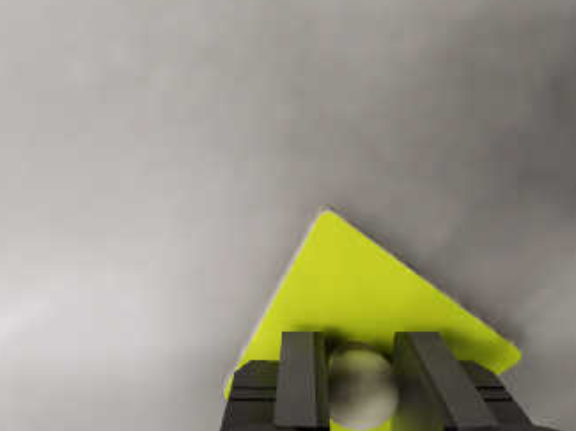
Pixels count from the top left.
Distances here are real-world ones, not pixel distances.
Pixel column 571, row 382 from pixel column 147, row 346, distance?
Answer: 3.0 inches.
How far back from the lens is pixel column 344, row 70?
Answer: 4.3 inches.
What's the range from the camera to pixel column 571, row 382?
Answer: 5.1 inches.
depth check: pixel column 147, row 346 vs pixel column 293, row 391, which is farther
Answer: Pixel column 147, row 346.
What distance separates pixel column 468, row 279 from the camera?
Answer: 4.8 inches.
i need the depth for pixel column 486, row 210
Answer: 4.6 inches.
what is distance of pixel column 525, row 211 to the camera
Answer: 4.6 inches.
